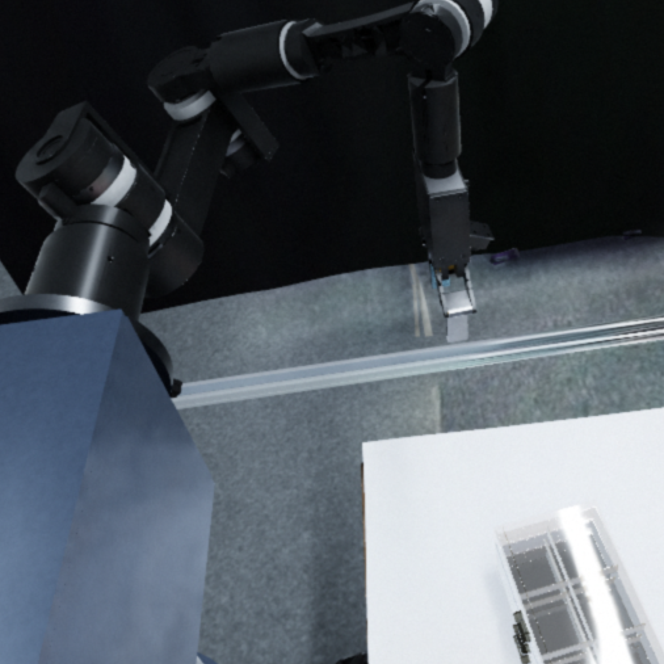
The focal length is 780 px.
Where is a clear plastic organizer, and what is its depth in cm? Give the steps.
Location: (563, 608)
Endpoints: (511, 615), (634, 583)
Apparent size = √((634 − 511)² + (615 − 583)²) = 127 px
Actual size ≈ 14.3 cm
Depth = focal length × actual size / apparent size = 780 × 14.3 / 127 = 87.8 cm
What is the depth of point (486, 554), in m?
1.031
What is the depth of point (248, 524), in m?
1.785
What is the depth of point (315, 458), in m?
1.890
